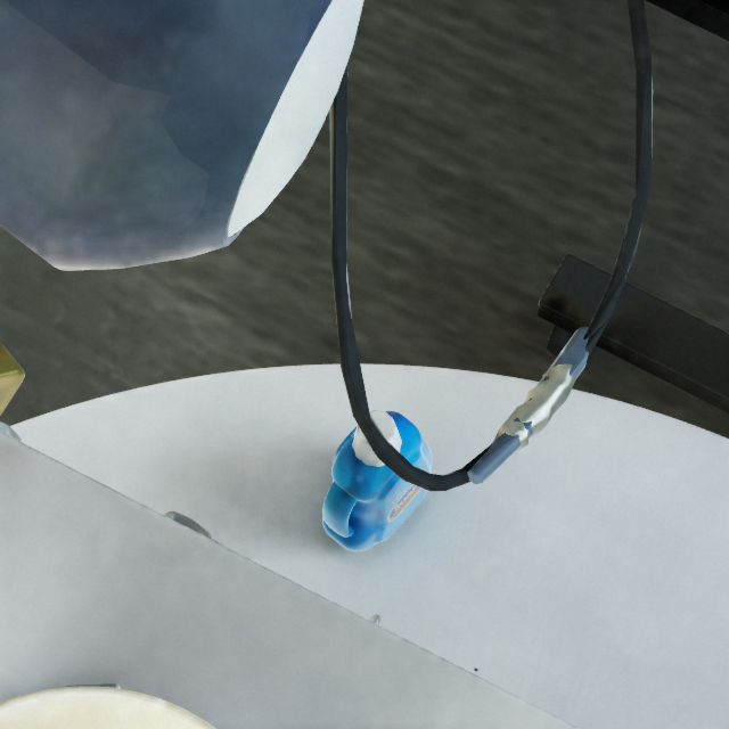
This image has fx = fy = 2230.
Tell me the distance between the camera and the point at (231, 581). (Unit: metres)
0.722 meters
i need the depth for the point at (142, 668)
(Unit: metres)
0.712 meters
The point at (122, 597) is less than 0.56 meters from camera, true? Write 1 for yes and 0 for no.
0
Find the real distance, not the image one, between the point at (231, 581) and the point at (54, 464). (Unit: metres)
0.072 meters
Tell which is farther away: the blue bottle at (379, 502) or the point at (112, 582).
the blue bottle at (379, 502)
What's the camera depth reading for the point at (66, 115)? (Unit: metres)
0.427 meters
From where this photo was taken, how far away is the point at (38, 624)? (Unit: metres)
0.718 meters
